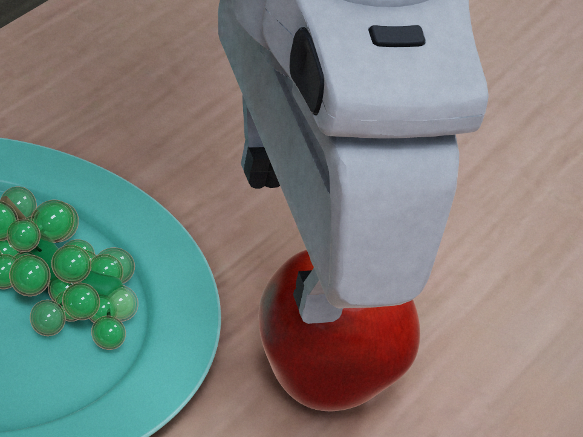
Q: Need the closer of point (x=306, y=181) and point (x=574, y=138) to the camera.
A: point (x=306, y=181)
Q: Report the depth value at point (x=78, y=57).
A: about 104.6 centimetres
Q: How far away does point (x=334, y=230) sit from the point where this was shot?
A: about 68.0 centimetres
